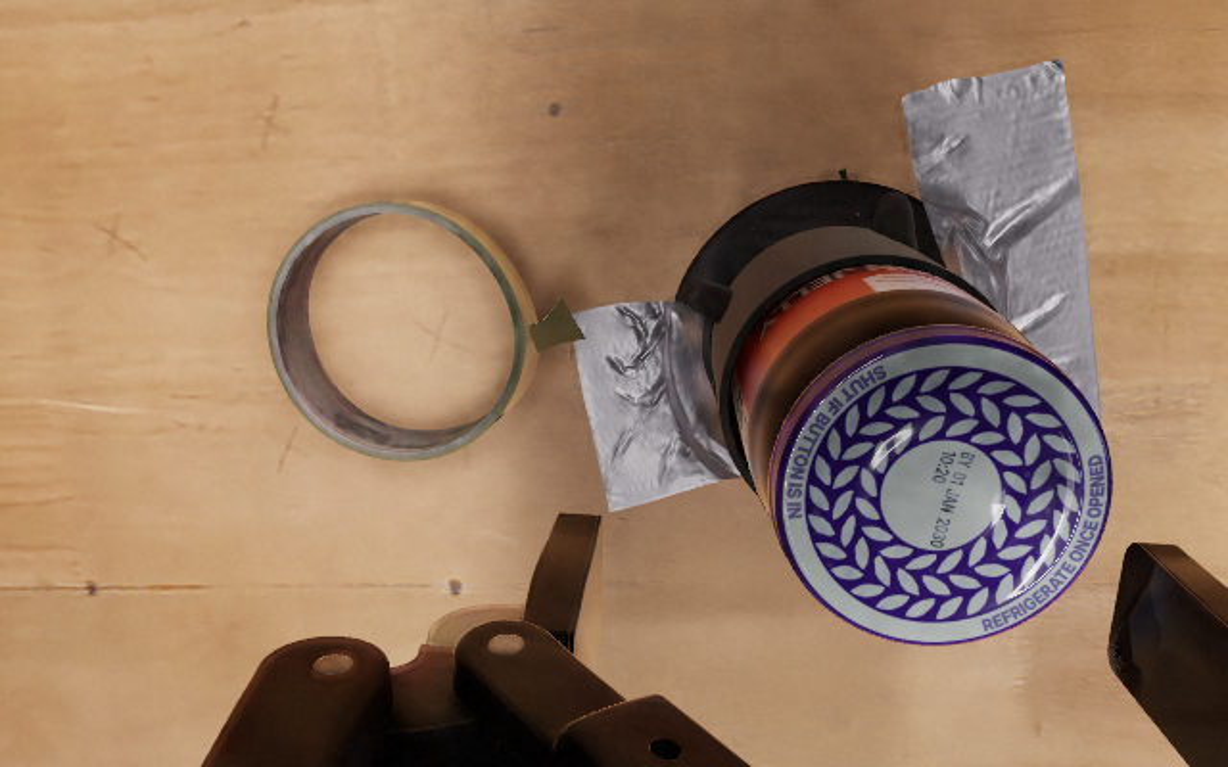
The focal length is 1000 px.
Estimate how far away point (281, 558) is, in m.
0.359
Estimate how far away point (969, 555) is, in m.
0.201
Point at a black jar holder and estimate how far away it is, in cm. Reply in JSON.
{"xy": [689, 348], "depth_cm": 32.3}
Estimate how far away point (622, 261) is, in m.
0.324
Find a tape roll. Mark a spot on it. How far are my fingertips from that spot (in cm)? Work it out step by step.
Where the fingertips would meet: pixel (840, 554), depth ≈ 17.0 cm
Tape roll: pixel (354, 424), depth ≈ 33.0 cm
Ahead = object depth − fingertip depth = 33.0 − 17.0 = 16.0 cm
Right of the fingertips ≈ -12.5 cm
Down from the fingertips ≈ -1.6 cm
Straight-line distance = √(ahead² + right² + down²) = √(16.0² + (-12.5)² + (-1.6)²) = 20.4 cm
